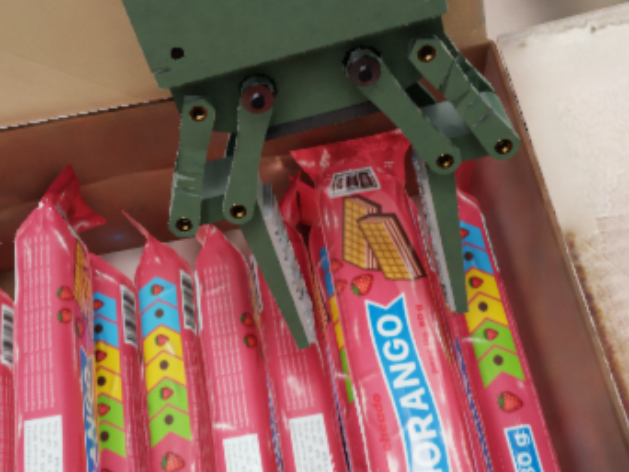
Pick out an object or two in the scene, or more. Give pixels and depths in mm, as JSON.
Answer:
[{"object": "pink packet", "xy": [376, 248], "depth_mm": 390}]

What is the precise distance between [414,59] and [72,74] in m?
0.156

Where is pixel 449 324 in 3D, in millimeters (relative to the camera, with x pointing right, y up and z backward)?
(64, -42, -424)

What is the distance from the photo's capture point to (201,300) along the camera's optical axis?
16.38 inches

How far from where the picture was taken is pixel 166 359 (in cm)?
40.3

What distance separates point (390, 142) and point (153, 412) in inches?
6.44

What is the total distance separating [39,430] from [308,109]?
0.172 meters

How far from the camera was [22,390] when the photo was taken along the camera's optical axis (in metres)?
0.359

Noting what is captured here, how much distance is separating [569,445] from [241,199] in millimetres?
174

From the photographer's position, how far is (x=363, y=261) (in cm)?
38.7

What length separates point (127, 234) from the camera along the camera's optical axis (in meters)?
0.464

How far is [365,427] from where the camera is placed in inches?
14.20

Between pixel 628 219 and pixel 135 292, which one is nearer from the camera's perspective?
pixel 628 219

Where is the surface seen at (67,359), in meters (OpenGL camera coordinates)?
(-0.103, -0.051, -0.366)

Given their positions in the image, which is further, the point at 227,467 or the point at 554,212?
the point at 227,467

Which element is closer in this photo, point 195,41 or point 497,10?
point 195,41

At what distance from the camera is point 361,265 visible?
1.269 ft

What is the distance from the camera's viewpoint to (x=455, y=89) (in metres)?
0.284
